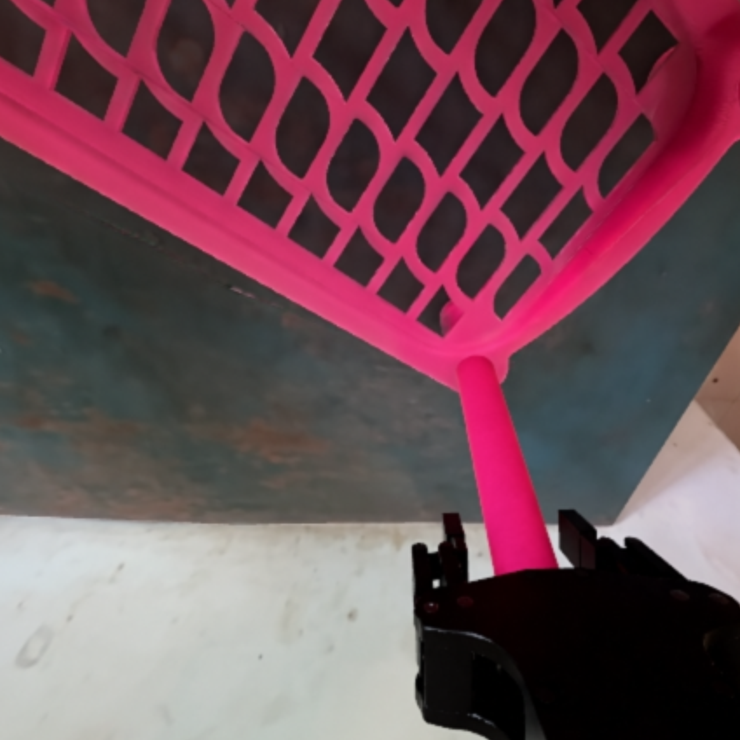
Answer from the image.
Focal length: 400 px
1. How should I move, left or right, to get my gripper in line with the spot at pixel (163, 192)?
Left.
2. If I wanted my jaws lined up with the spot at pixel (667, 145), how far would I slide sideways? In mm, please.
Right by 94mm.
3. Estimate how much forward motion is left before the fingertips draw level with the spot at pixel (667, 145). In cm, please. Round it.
About 4cm.
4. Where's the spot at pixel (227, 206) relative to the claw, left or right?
Left.
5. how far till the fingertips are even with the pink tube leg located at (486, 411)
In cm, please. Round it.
About 4cm.
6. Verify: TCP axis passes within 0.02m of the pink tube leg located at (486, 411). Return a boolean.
False
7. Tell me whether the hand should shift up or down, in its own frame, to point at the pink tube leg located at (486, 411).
Up.
